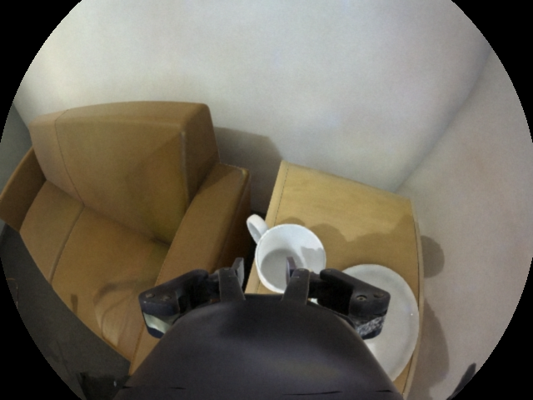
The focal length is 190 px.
The sideways and vertical offset from the gripper's axis to the surface at (191, 213) is 17 centimetres to the left and 4 centimetres up.
The TCP must translate sideways to align with the surface at (335, 264), by 13 centimetres to the right.
The surface at (191, 213) sits 40 centimetres from the camera.
In the plane normal to the approach direction, the tool must move to align with the surface at (176, 113) by 18 centimetres to the left and 25 centimetres up.
Counting only the direction the gripper points, the surface at (335, 264) is ahead of the jaw tips by 15 centimetres.
